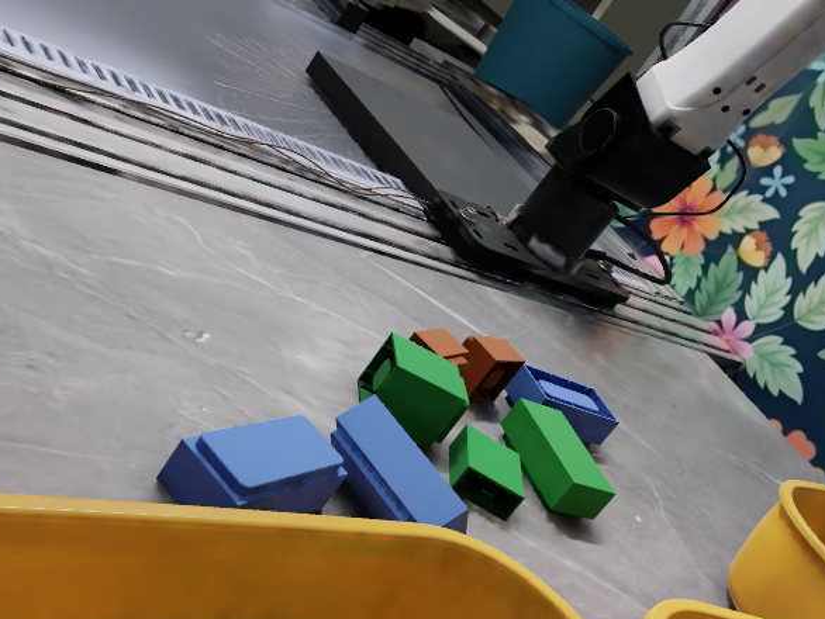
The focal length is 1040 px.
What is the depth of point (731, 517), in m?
0.671
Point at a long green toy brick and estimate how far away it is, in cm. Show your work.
Position in the image: (524, 426)
Opposite edges: (515, 403), (592, 518)
Size in pixels = sqrt((592 - 515)^2 + (518 - 403)^2) = 138 px
True size ≈ 7.2 cm
Depth = focal length * true size / size in pixels = 1040 * 7.2 / 138 = 54.3 cm
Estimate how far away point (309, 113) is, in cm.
84.2
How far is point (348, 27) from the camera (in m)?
1.168
